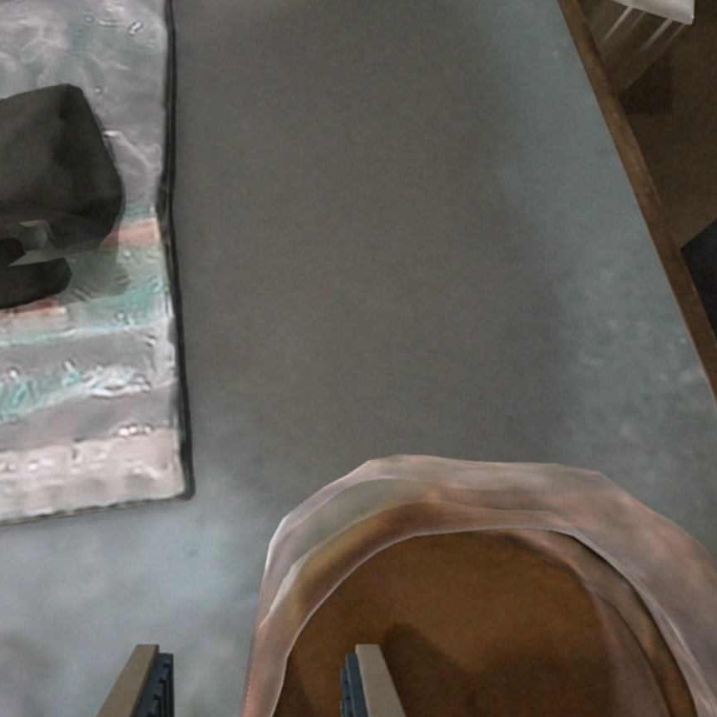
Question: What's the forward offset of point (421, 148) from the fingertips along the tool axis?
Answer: I'd say 8.4 in.

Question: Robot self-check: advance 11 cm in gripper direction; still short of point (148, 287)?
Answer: yes

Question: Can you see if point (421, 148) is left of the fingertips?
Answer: no

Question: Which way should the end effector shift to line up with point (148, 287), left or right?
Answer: Left.

